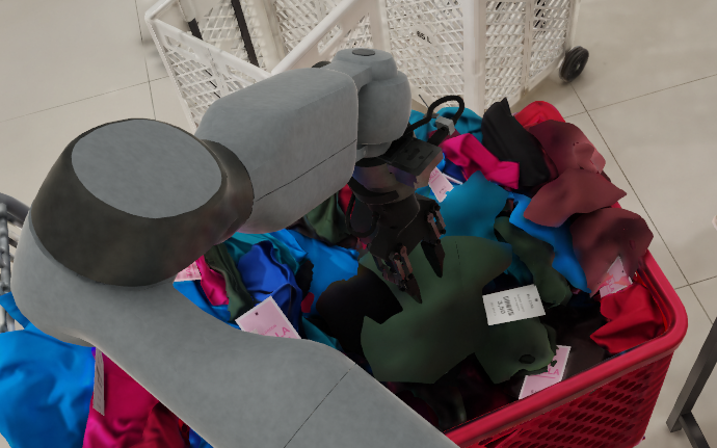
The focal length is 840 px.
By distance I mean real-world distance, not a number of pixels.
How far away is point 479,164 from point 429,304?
251 millimetres

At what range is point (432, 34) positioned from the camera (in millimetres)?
2120

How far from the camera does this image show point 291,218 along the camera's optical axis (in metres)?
0.642

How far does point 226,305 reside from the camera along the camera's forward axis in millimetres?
1008

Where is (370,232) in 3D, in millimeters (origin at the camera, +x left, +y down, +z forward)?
(-13, 9, 875)

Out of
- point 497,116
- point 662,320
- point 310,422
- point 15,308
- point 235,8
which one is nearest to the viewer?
point 310,422

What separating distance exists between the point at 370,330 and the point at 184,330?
554 millimetres

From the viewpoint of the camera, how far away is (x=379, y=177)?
82.2 cm

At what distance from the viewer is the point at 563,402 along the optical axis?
3.268ft

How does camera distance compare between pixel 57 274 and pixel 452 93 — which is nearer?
pixel 57 274

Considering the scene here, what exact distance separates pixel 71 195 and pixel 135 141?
0.058 metres

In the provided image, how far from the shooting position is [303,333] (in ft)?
3.249

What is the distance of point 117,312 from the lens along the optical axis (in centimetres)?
46.2

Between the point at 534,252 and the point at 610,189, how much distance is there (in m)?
0.148

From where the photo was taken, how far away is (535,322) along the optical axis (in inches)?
43.53

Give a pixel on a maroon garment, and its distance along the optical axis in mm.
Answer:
(548,202), 1132 mm

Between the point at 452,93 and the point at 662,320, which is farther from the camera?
the point at 452,93

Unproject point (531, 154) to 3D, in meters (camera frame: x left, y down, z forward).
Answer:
(-0.242, -0.097, 1.166)
